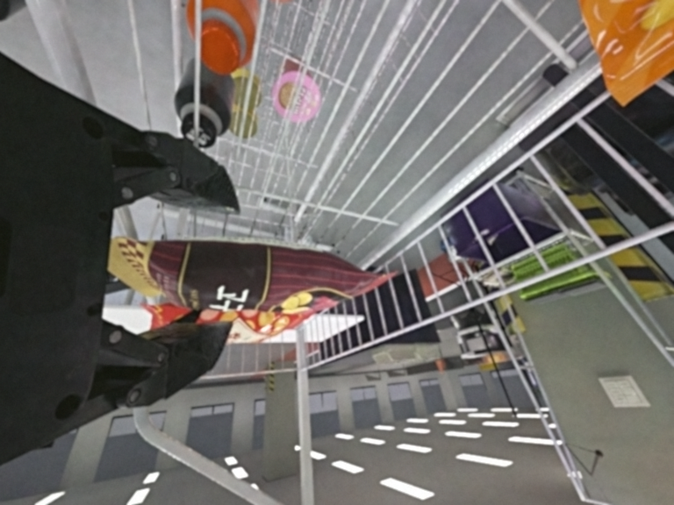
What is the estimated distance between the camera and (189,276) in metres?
0.17

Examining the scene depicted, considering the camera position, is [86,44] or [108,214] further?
[86,44]

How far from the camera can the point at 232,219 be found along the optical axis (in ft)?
4.92

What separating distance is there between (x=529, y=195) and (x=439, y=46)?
91.6 centimetres

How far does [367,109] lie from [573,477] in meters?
1.91

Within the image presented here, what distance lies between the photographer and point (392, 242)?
27.2 centimetres

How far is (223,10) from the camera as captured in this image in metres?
0.22

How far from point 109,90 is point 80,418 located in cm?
121.9

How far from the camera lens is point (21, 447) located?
5.0cm

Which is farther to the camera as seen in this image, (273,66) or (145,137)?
(273,66)

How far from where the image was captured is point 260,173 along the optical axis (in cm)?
121.9

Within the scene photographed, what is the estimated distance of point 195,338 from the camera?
12.5 cm

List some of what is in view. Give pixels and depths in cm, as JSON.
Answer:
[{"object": "white wire rack", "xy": [469, 173], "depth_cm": 19.4}]

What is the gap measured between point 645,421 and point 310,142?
189.7 centimetres

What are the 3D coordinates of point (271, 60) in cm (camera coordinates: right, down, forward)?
(-22.2, -65.1, 82.3)

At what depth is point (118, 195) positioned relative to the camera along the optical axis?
83mm

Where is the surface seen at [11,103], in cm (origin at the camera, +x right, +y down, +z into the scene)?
(-6.4, -2.9, 4.7)

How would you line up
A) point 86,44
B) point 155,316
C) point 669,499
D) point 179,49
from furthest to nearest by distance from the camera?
1. point 669,499
2. point 86,44
3. point 179,49
4. point 155,316
